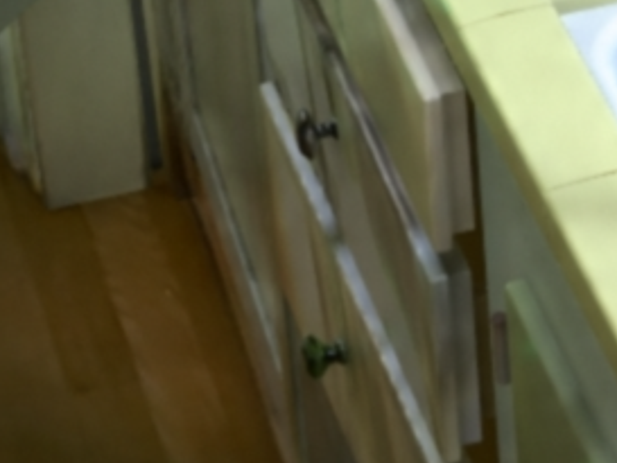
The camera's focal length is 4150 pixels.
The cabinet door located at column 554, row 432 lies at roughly 225 centimetres from the camera.
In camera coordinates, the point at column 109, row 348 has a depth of 347 centimetres.
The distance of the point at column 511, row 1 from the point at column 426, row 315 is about 29 centimetres.
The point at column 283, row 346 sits 311 centimetres from the camera.
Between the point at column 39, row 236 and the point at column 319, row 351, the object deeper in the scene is the point at column 39, row 236.
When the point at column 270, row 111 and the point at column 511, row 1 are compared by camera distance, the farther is the point at column 270, row 111.
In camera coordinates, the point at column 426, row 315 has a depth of 247 centimetres.
